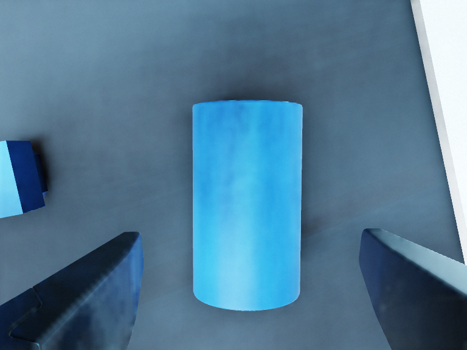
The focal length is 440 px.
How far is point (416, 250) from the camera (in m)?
0.092
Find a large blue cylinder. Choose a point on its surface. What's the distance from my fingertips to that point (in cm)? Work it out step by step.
Where the fingertips would meet: at (252, 250), depth ≈ 11.1 cm
Large blue cylinder: at (261, 274), depth ≈ 12.0 cm
Forward = object depth − fingertip depth = 12.0 − 11.1 = 0.9 cm
Right of the fingertips ≈ 0.3 cm
Down from the fingertips ≈ 0.8 cm
Straight-line distance = √(forward² + right² + down²) = √(0.9² + 0.3² + 0.8²) = 1.2 cm
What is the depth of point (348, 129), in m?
0.151
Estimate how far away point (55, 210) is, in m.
0.149
